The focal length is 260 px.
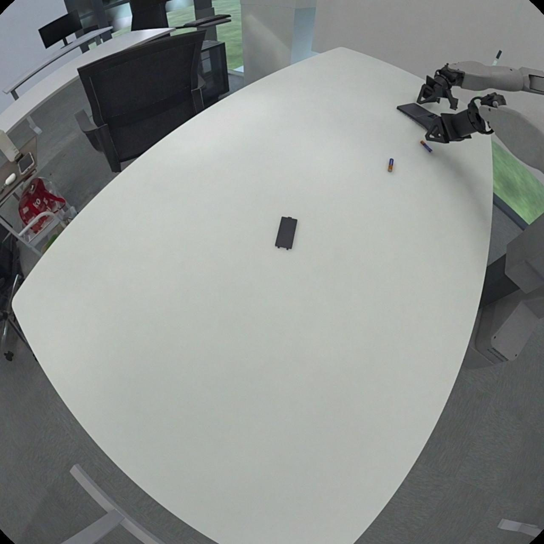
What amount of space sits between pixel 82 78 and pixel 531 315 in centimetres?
193.3

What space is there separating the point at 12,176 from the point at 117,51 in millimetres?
1088

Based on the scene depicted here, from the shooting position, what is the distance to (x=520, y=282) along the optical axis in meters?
0.65

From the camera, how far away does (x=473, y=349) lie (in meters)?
0.89

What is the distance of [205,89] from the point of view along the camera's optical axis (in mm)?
1678

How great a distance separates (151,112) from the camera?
817mm

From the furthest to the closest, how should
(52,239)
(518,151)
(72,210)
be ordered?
1. (72,210)
2. (52,239)
3. (518,151)

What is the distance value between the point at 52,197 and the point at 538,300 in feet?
7.68

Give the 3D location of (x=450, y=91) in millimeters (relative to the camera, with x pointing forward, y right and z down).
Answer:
(402, 425, -431)

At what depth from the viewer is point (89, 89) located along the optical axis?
1.827 ft

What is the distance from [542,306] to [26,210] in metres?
2.43

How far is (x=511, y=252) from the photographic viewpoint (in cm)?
68.8

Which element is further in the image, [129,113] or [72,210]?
[72,210]

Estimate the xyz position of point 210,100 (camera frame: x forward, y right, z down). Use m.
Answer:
(1.801, -0.517, -1.441)

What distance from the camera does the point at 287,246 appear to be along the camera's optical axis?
42.0 cm

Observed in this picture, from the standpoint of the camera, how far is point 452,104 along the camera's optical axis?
15.97 inches

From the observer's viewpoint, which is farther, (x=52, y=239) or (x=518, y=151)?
(x=52, y=239)

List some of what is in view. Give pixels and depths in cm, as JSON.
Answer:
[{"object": "office chair", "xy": [165, 99], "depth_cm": 81.6}, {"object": "dark grey calculator", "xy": [417, 113], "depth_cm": 61.5}, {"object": "black battery cover", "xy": [286, 241], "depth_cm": 42.4}, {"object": "red bag", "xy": [39, 202], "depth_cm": 92.6}]
